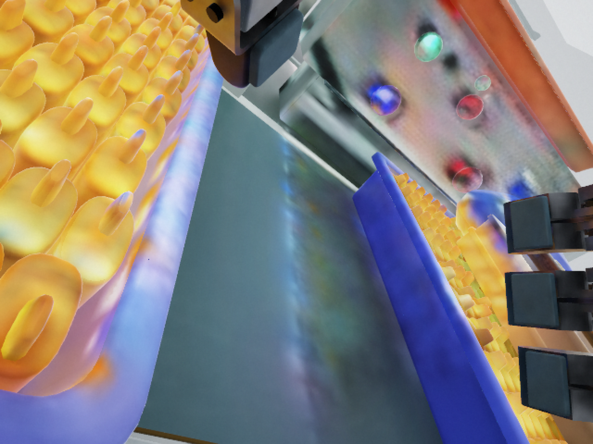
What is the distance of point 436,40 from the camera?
0.495 metres

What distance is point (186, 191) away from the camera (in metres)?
0.187

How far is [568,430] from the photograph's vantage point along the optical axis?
0.359m

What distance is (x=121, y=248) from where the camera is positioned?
0.149 m

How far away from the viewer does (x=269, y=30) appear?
0.105 metres

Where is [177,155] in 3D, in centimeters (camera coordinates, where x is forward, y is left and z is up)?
(20.2, 6.5, 3.6)

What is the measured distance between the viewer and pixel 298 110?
22.94 inches

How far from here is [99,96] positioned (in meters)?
0.189

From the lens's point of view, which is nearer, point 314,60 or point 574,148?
point 314,60

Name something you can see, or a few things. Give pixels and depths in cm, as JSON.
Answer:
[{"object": "blue tray", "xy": [466, 368], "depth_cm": 36.8}, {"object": "orange-red tray", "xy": [516, 42], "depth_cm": 47.8}]

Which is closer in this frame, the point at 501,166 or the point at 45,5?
the point at 45,5

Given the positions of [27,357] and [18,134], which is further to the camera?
[18,134]

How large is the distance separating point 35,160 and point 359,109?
487mm

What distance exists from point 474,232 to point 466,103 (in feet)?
0.642

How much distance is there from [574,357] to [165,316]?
159 mm

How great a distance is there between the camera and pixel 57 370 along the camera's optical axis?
0.442 ft

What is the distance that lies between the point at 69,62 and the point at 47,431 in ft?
0.568

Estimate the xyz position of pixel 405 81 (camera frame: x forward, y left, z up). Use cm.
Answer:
(54.1, -15.9, 20.6)
